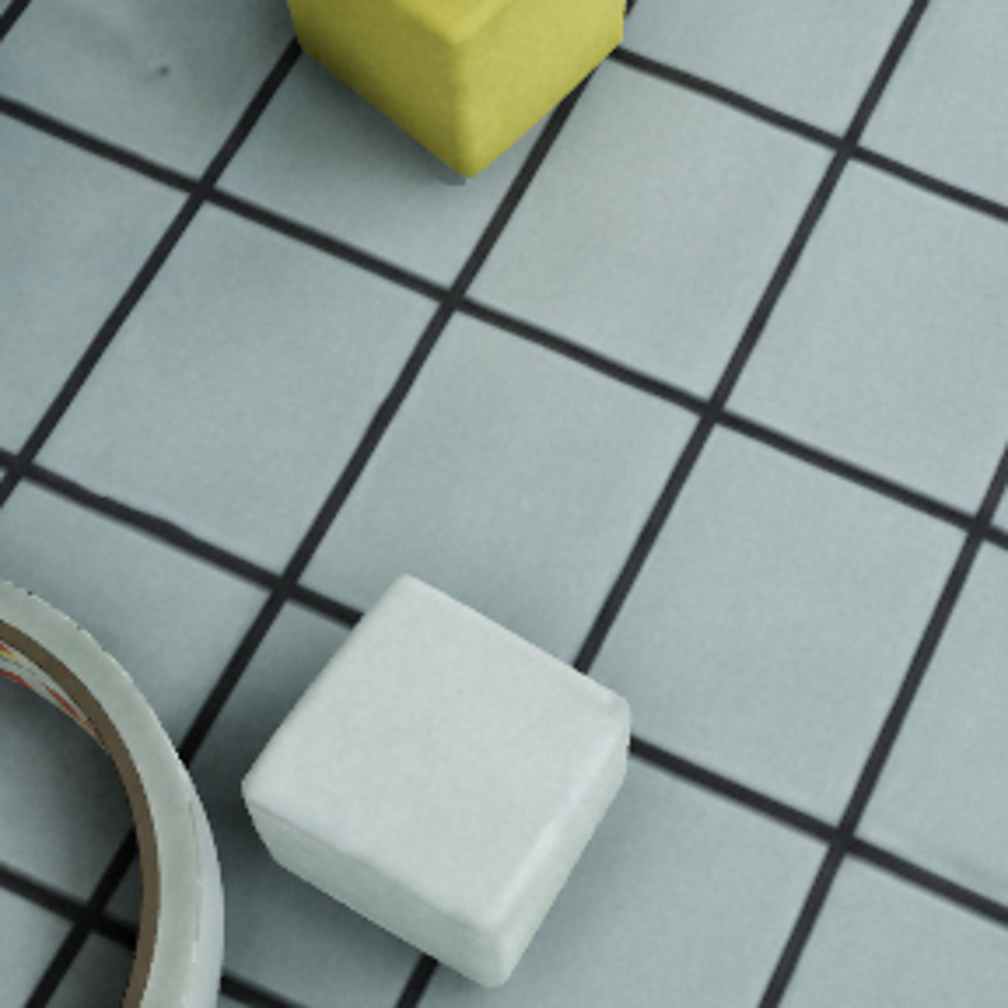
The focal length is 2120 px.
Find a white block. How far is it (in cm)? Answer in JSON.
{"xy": [428, 740], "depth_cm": 23.5}
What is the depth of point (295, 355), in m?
0.284
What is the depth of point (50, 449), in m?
0.276
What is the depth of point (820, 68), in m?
0.309
